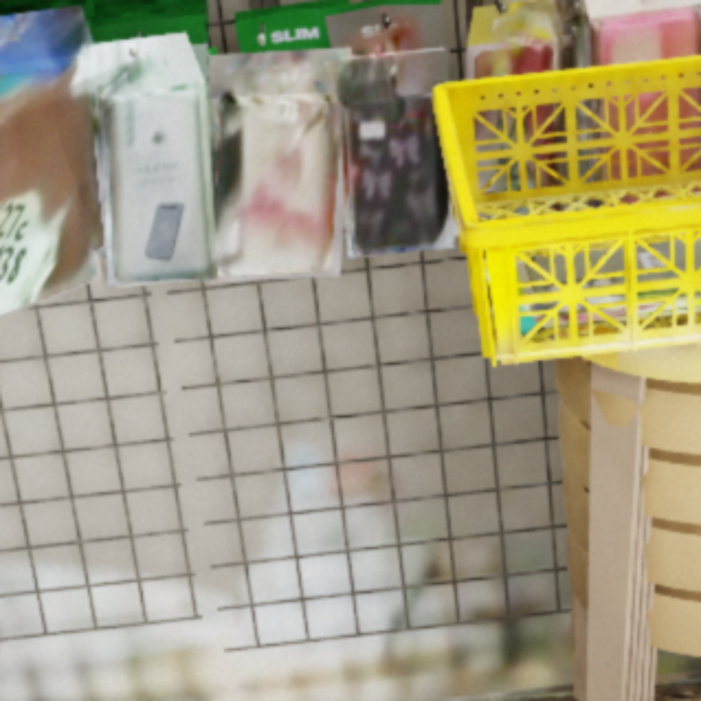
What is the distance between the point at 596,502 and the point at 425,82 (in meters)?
0.42

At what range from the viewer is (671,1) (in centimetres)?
167.6

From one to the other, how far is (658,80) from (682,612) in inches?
17.34

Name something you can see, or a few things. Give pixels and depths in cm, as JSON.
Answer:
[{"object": "yellow plastic crate", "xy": [594, 227], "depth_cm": 136.4}]

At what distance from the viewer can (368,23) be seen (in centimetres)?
173.0

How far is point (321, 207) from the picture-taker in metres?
1.79

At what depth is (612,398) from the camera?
1.51 meters

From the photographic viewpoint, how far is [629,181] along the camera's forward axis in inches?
66.17

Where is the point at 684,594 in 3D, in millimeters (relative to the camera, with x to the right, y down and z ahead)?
(267, 195, 1575)

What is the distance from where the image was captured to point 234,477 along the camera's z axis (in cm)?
207.0

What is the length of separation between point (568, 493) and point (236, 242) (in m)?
0.40

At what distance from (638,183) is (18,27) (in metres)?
0.55

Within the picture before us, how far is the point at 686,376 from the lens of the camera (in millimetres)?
1462

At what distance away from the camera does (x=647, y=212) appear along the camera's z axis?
1.36 m

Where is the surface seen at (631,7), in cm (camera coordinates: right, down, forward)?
(24.0, -29.2, 167.5)
